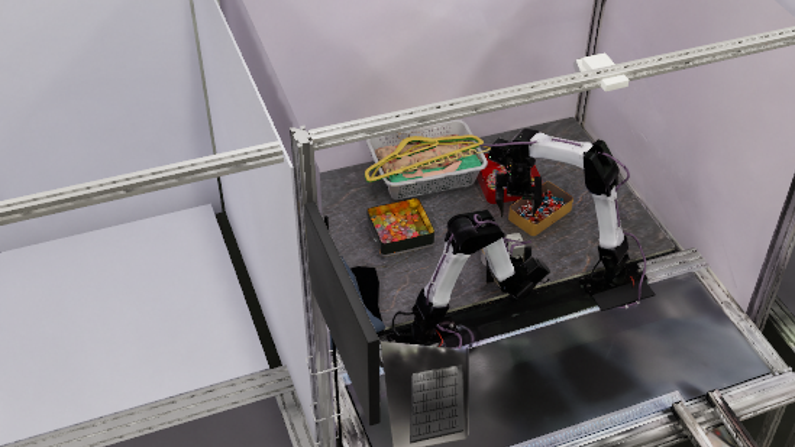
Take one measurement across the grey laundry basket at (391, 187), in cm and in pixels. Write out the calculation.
Real size: about 32.5 cm
Edge pixels: (389, 192), (487, 164)
Size in the image = sqrt((487 - 389)^2 + (192 - 164)^2) = 102 px
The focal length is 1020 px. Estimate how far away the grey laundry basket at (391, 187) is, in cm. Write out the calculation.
Depth = focal length * real size / size in the image = 1020 * 32.5 / 102 = 325.0 cm
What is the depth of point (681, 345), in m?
2.890
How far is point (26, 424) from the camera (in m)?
2.602
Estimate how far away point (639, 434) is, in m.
2.672
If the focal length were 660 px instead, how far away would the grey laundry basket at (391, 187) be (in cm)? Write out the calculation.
Depth = focal length * real size / size in the image = 660 * 32.5 / 102 = 210.3 cm
